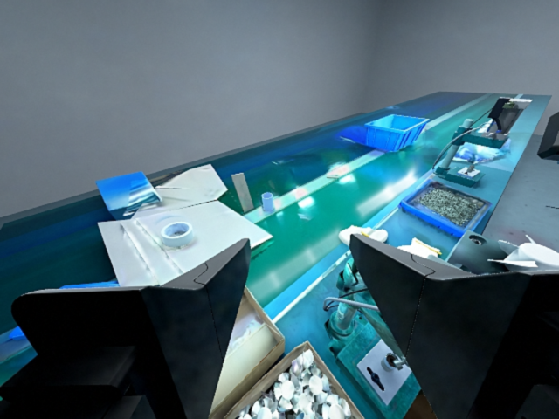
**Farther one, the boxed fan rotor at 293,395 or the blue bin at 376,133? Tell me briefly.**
The blue bin, I'd say.

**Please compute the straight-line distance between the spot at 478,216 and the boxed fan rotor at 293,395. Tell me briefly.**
Looks like 855mm.

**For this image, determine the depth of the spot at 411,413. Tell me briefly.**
Roughly 639mm from the viewpoint.

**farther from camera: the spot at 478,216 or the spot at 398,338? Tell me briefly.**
My answer is the spot at 478,216.

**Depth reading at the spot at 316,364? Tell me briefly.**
Somewhere near 357mm.

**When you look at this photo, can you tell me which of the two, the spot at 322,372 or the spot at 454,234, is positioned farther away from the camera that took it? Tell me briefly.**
The spot at 454,234 lies farther out.

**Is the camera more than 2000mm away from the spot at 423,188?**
no

